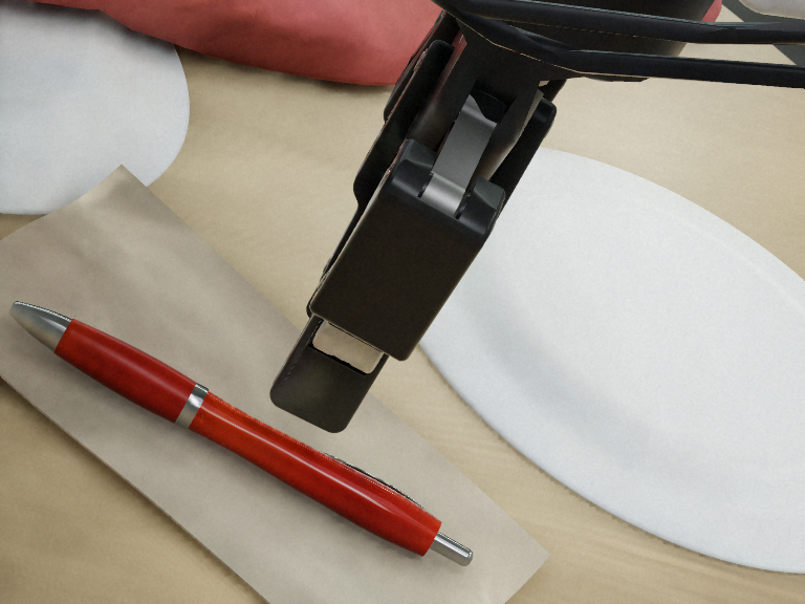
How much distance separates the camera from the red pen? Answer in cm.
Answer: 84.1
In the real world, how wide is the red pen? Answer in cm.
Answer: 1.1
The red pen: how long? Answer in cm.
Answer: 13.8
